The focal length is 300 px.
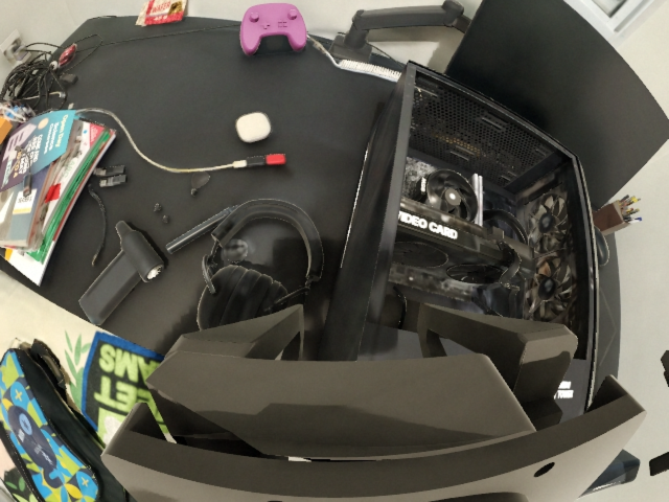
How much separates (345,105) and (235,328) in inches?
21.95

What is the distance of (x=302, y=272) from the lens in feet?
1.409

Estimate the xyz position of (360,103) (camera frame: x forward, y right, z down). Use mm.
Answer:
(544, 52, -298)

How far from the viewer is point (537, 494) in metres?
0.032

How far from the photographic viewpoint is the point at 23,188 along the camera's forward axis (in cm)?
28.2

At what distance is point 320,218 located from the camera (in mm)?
458

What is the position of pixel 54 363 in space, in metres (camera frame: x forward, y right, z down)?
(0.397, -0.596, 0.239)

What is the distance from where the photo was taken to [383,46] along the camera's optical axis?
23.32 inches

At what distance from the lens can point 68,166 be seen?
34.4cm

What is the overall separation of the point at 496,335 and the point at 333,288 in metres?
0.362

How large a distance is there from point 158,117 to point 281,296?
1.378 feet

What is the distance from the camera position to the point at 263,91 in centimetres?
50.7

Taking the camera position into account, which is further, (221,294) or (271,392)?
(221,294)

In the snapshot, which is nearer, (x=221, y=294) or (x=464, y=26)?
(x=221, y=294)

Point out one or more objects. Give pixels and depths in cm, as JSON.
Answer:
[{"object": "black handheld air blower", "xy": [98, 294], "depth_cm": 32.7}, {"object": "slim black cylinder", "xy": [213, 224], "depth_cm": 40.7}, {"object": "black pc case", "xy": [367, 313], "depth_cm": 23.3}, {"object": "black headphones", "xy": [222, 296], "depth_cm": 31.0}, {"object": "teal flyer", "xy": [59, 133], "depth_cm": 32.0}]

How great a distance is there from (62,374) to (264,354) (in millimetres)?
687

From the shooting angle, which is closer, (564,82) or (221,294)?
(221,294)

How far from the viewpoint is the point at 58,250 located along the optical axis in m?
0.344
